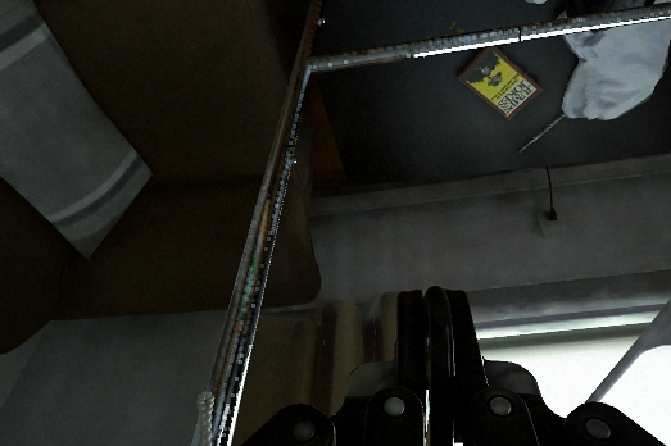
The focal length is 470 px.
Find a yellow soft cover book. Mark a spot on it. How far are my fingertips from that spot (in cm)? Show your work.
Where the fingertips would meet: at (431, 315), depth ≈ 14.3 cm
Yellow soft cover book: at (497, 71), depth ≈ 110.2 cm
Forward = object depth − fingertip depth = 110.2 − 14.3 = 95.9 cm
Right of the fingertips ≈ 23.3 cm
Down from the fingertips ≈ -41.7 cm
Straight-line distance = √(forward² + right² + down²) = √(95.9² + 23.3² + (-41.7)²) = 107.1 cm
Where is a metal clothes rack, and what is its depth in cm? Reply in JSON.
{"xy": [231, 378], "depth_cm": 33.9}
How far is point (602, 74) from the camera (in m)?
1.086
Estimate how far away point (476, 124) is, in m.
1.230
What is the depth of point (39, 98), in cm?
101.3
